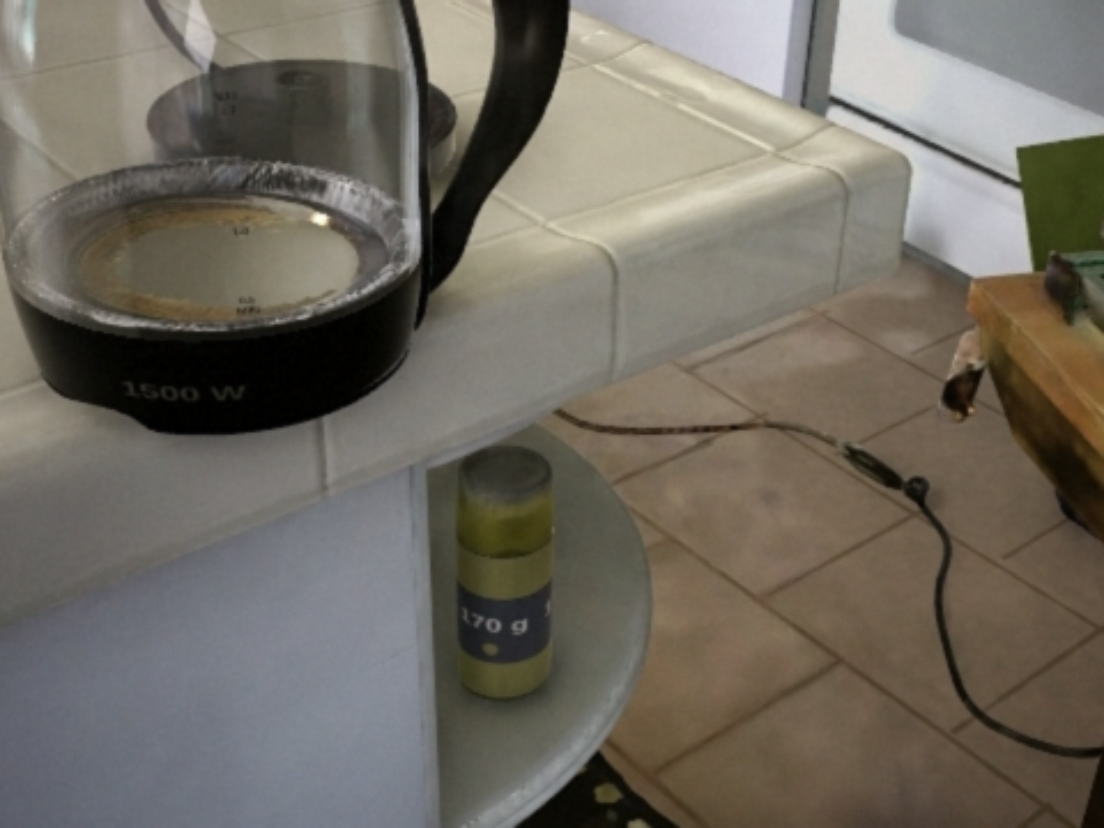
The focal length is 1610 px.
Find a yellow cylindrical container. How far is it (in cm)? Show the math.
Position in the image: (491, 601)
Opposite edges: (457, 616), (552, 616)
Apparent size = 552 - 457 = 95 px
True size ≈ 5.4 cm
Distance from the camera = focal length × true size / apparent size = 1610 × 5.4 / 95 = 91.5 cm
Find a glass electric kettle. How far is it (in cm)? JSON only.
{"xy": [249, 201], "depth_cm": 54.6}
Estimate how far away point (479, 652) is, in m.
0.924
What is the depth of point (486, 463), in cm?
88.7
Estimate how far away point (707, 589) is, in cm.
201.5
